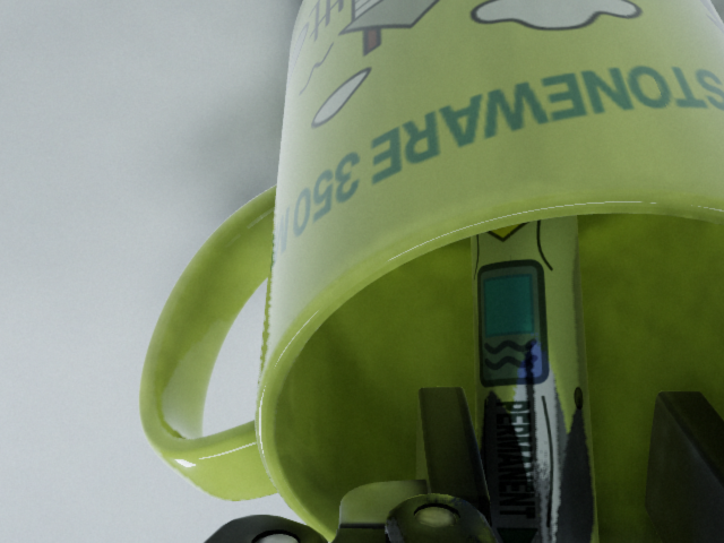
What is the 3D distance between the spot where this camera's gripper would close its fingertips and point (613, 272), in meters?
0.06

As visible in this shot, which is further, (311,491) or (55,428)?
(55,428)

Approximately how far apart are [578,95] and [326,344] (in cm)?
7.2

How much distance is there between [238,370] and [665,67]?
16.6 cm

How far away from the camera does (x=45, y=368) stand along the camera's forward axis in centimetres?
27.4

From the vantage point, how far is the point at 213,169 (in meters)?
0.23

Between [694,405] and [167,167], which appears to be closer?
[694,405]

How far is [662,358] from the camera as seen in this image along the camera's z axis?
0.19m

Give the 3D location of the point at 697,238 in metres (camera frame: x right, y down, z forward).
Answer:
(0.064, -0.006, 0.197)

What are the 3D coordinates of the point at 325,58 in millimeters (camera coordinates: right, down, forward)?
(-6, -35, 167)

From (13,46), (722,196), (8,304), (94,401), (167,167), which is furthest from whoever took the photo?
(94,401)

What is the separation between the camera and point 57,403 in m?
0.28

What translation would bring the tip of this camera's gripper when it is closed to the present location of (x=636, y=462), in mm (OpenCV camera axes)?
(17, 5, 14)

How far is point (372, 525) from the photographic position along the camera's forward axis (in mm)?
127

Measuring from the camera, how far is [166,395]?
0.19 m

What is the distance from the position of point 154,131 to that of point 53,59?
2.6 centimetres

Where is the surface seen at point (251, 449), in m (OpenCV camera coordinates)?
(-0.018, 0.029, 0.168)

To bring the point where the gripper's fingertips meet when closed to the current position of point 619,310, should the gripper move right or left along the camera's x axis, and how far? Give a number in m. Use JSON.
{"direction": "right", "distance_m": 0.020}

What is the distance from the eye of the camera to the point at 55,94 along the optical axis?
216mm

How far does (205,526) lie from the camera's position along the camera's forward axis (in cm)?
32.6

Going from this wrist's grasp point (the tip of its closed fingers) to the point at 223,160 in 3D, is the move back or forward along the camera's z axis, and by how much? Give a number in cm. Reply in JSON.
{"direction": "forward", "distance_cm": 6.2}

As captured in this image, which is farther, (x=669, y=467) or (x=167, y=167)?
(x=167, y=167)

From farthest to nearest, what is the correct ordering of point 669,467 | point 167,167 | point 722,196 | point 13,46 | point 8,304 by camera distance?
point 8,304 → point 167,167 → point 13,46 → point 669,467 → point 722,196

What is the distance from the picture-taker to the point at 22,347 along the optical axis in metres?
0.27

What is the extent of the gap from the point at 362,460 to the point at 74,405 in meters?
0.14

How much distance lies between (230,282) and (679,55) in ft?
0.36

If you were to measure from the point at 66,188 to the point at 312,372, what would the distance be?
9.3cm
